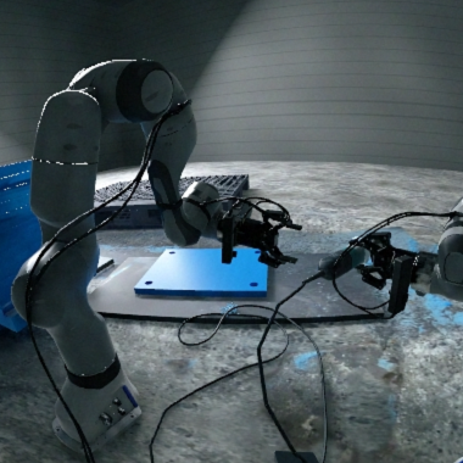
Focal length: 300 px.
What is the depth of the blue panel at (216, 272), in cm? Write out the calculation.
Physical span ≈ 46.3 cm
Edge pixels: (146, 272), (267, 272)
Apparent span = 267 - 146 = 121 px
Distance from the camera = focal length * physical span / apparent span = 300 * 46.3 / 121 = 114.8 cm
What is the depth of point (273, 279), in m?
1.070
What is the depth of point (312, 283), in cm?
102.5
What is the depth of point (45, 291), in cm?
34.6
